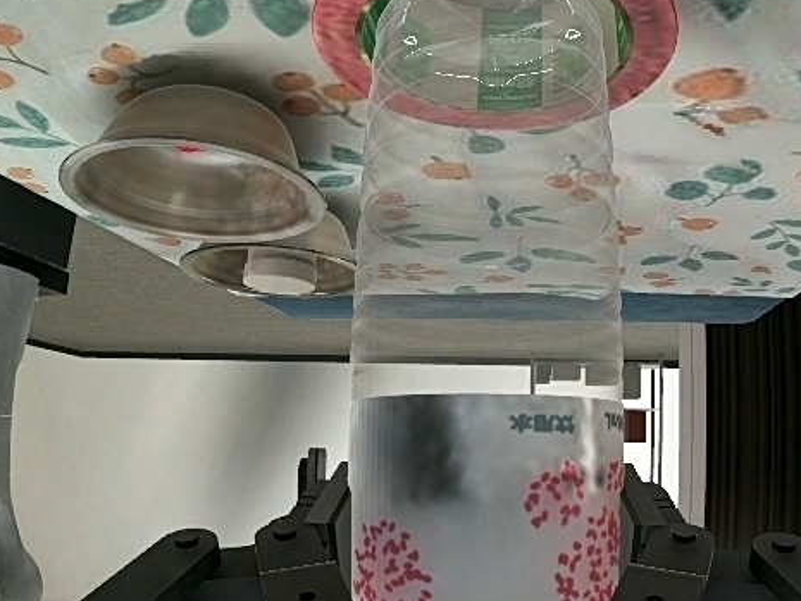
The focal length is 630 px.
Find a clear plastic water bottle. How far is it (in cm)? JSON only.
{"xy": [510, 436], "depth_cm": 11.7}
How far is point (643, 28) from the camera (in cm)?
14.9
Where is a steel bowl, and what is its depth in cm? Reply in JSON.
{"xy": [138, 154], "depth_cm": 29.1}
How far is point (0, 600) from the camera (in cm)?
45.4
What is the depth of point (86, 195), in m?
0.27
